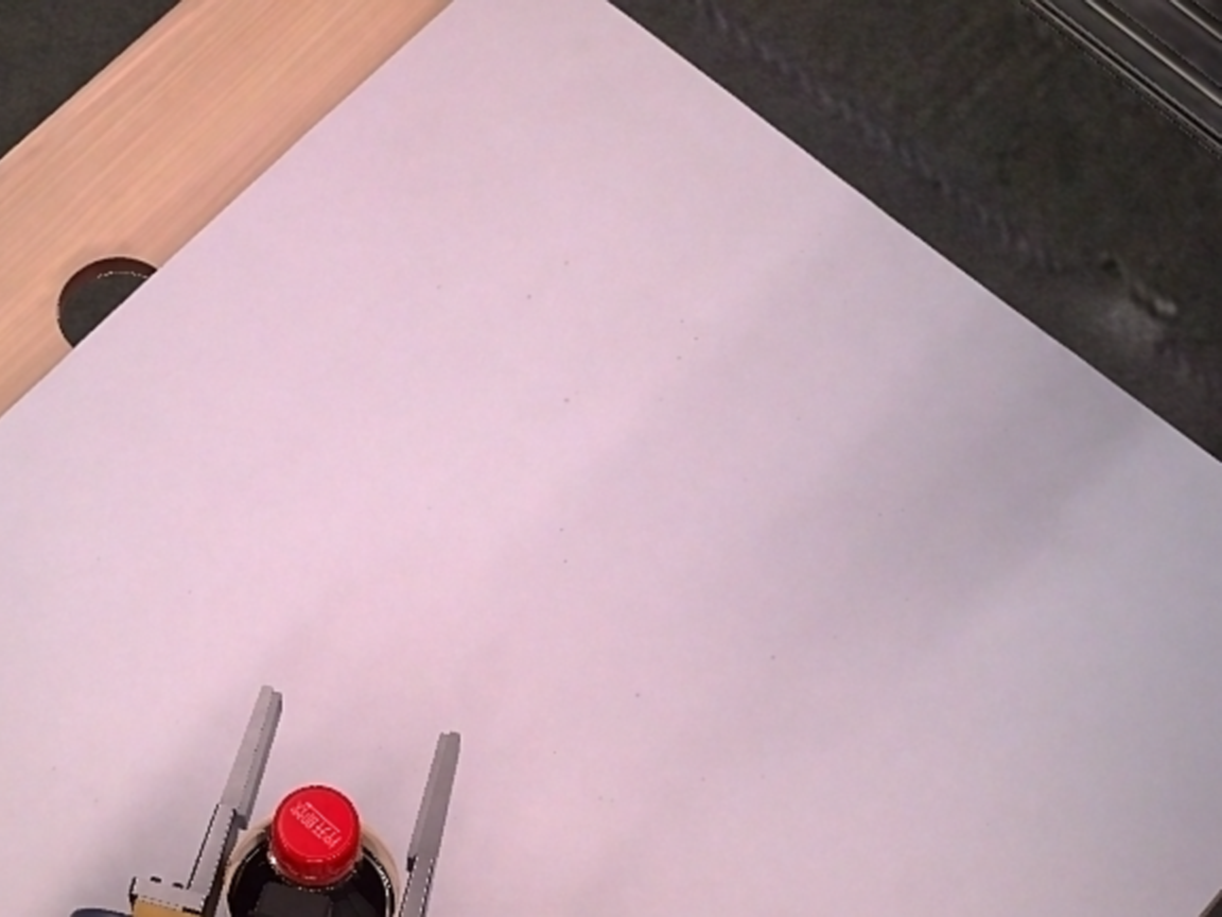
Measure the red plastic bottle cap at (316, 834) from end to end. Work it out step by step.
Physical span ~ 3.1 cm
Opposite edges: (316, 785), (316, 876)
Span in pixels = 876 - 785 = 91 px
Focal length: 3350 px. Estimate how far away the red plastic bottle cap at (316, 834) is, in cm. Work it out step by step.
Depth = focal length * physical span / span in pixels = 3350 * 3.1 / 91 = 114.1 cm
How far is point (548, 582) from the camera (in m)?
1.361
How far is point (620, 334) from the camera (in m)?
1.412
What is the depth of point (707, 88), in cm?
146.7
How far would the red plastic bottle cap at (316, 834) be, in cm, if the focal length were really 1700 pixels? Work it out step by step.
Depth = focal length * physical span / span in pixels = 1700 * 3.1 / 91 = 57.9 cm
